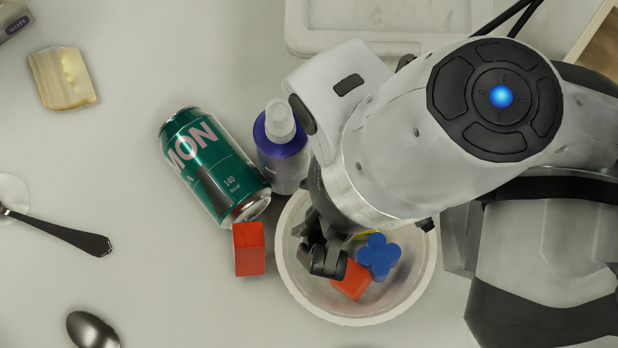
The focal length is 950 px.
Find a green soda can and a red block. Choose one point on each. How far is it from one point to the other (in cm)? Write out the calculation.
Green soda can: at (216, 182), depth: about 91.6 cm
Red block: at (246, 238), depth: about 89.8 cm
Offset in the image plane: about 6.1 cm
Depth offset = 91.6 - 89.8 = 1.8 cm
Straight-line distance = sqrt(offset in the image plane^2 + depth offset^2) = sqrt(6.1^2 + 1.8^2) = 6.4 cm
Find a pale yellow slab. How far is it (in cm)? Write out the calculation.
Position in the image: (58, 94)
Opposite edges: (36, 87), (88, 70)
Size in pixels = sqrt((88 - 36)^2 + (87 - 70)^2) = 55 px
Real size: about 5.6 cm
Depth = focal length * real size / size in pixels = 950 * 5.6 / 55 = 96.7 cm
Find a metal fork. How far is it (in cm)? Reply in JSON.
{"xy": [104, 244], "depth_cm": 96.2}
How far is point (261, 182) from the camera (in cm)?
92.5
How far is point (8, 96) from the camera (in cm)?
100.8
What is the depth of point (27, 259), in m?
0.961
